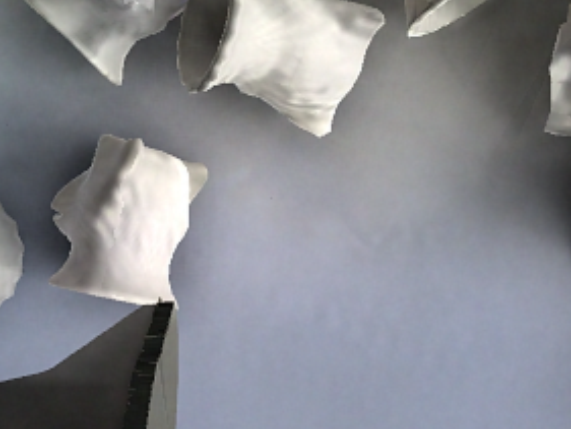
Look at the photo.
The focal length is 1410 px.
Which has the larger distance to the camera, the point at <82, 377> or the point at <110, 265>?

Farther: the point at <110, 265>

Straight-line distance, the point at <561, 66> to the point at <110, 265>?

8.9cm

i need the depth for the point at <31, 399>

Maybe 9.9cm.

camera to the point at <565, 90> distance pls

It's roughly 25.6cm from the lens.

